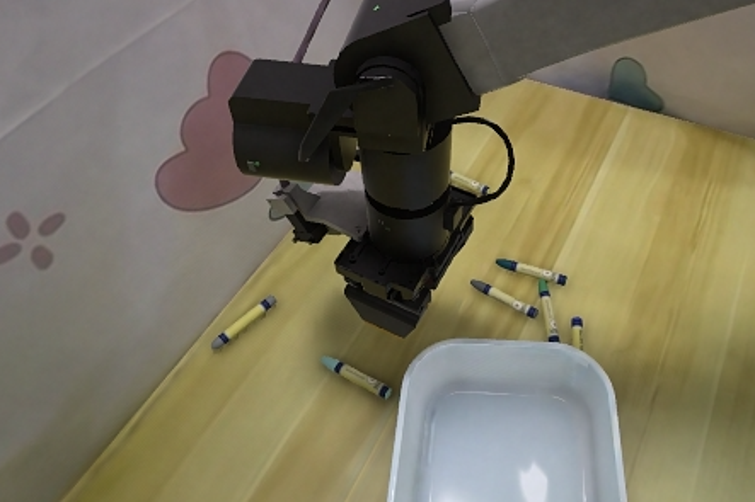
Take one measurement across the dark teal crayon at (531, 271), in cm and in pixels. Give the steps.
Real size ≈ 7.1 cm
Edges: (496, 261), (565, 281)
Size in pixels = sqrt((565 - 496)^2 + (281 - 261)^2) = 72 px
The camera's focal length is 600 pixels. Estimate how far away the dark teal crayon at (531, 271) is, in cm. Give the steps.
Depth = focal length * real size / size in pixels = 600 * 7.1 / 72 = 59.2 cm
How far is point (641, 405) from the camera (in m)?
0.51
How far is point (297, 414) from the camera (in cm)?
52.4
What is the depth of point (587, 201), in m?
0.67
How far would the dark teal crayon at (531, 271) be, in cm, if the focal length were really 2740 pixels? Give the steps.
Depth = focal length * real size / size in pixels = 2740 * 7.1 / 72 = 270.2 cm
